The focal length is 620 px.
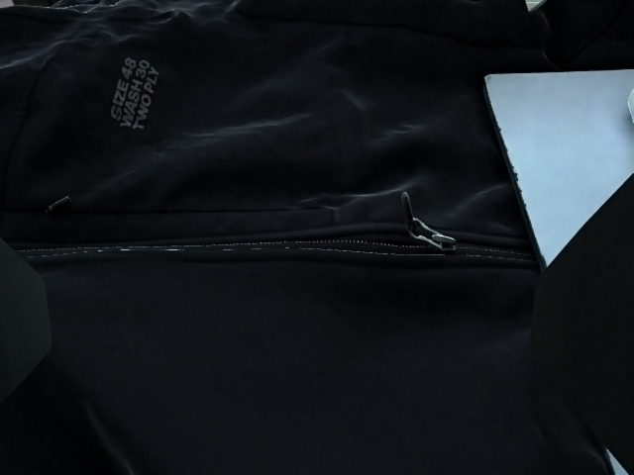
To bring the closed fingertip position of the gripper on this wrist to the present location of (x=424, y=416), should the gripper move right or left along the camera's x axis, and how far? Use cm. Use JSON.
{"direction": "right", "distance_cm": 5.1}

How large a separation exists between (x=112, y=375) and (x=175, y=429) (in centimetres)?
3.7

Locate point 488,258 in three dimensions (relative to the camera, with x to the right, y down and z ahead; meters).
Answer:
(0.088, 0.011, 0.321)

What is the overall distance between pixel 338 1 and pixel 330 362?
0.776ft

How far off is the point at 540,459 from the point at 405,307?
0.092 metres

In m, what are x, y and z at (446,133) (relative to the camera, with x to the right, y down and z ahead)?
(0.077, -0.062, 0.372)

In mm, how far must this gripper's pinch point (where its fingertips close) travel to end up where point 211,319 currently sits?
202

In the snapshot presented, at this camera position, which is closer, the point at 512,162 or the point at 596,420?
the point at 596,420

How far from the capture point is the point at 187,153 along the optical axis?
0.345 meters

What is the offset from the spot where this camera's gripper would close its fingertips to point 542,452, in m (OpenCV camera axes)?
(0.098, 0.079, 0.165)

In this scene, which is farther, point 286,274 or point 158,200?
point 158,200

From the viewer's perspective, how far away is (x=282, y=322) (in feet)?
0.965

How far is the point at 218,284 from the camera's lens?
30.3cm

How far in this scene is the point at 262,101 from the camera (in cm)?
37.7

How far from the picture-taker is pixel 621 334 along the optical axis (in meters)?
0.069

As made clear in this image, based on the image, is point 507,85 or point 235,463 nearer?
point 235,463

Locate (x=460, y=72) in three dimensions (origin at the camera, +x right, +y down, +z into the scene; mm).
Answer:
(94, -108, 408)

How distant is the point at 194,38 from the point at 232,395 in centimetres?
23.9

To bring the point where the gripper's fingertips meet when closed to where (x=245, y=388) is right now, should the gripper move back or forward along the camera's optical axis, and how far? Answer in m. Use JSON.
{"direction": "forward", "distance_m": 0.175}

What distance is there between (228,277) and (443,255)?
0.355ft

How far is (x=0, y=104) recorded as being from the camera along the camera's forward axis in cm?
33.9

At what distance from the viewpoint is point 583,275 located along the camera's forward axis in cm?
7.7

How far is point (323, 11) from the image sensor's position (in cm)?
40.0

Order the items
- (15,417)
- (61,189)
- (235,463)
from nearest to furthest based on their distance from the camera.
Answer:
(235,463), (15,417), (61,189)

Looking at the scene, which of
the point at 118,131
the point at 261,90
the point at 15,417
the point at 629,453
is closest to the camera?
the point at 629,453

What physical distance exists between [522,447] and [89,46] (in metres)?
0.319

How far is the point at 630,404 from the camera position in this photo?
0.220 ft
